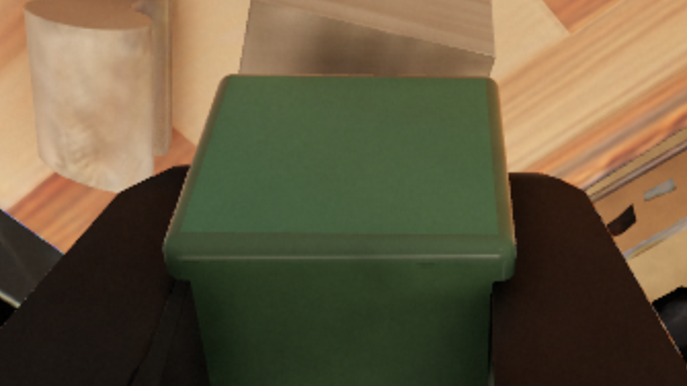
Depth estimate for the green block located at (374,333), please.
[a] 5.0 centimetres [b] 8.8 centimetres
b
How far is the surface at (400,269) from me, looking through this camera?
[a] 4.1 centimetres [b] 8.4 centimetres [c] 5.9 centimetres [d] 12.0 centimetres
b
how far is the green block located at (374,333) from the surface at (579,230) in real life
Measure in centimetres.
2.0 centimetres.
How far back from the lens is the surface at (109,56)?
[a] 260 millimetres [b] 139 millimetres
a
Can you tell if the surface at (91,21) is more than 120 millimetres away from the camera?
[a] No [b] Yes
b
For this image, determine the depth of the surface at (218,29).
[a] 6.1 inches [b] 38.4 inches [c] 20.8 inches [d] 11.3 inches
d
